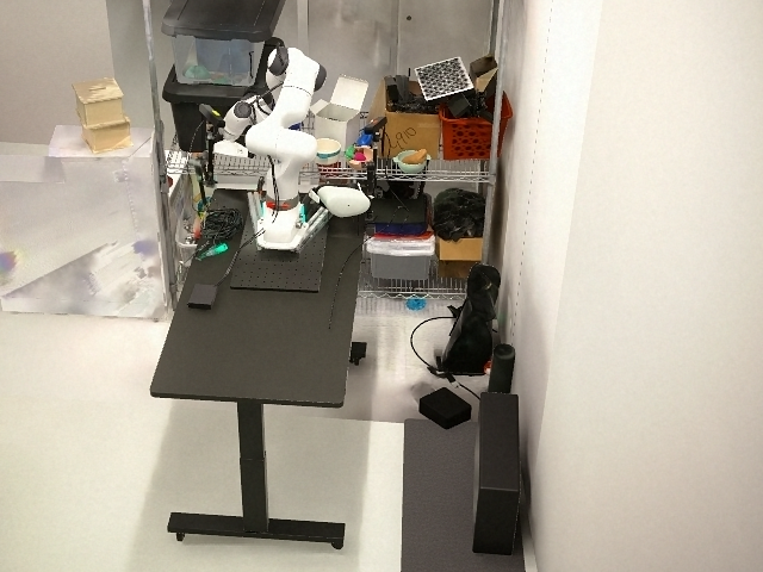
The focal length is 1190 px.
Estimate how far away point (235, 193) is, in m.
4.583
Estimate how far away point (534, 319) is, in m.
4.212
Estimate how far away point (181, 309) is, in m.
3.987
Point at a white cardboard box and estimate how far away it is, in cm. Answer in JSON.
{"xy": [337, 117], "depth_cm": 501.4}
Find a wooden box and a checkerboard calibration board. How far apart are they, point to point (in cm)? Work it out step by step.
Wooden box: at (99, 95), depth ≈ 459.5 cm
Checkerboard calibration board: at (434, 87), depth ≈ 479.5 cm
Offset across the image ≈ 130.6 cm
Depth offset = 479.5 - 459.5 = 20.0 cm
Straight-line distance = √(offset across the image² + depth offset²) = √(130.6² + 20.0²) = 132.1 cm
